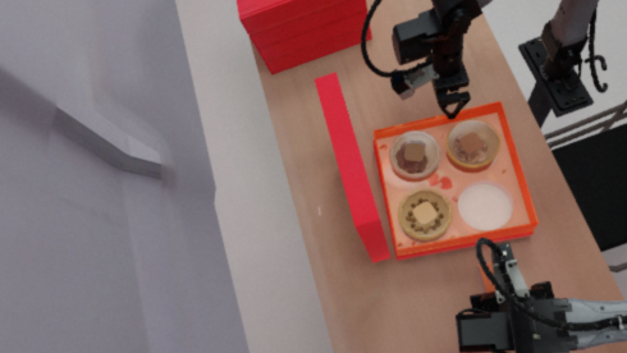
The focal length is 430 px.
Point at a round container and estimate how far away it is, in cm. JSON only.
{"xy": [465, 149], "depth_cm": 92.1}
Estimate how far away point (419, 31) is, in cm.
75.1
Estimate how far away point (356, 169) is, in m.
0.72
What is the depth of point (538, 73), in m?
1.03
